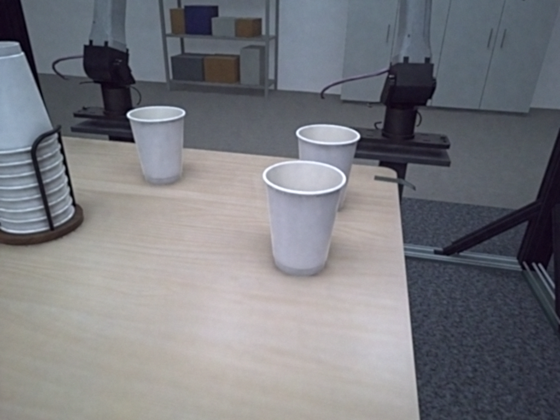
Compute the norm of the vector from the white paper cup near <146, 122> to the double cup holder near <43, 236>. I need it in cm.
around 21.8 centimetres

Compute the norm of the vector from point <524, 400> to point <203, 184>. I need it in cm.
around 111.3 centimetres

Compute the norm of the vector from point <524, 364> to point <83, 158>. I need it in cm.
around 136.4 centimetres

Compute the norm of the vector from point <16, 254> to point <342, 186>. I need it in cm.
around 39.0 centimetres

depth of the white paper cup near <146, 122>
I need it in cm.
around 62.9 centimetres

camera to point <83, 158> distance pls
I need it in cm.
around 79.1 centimetres

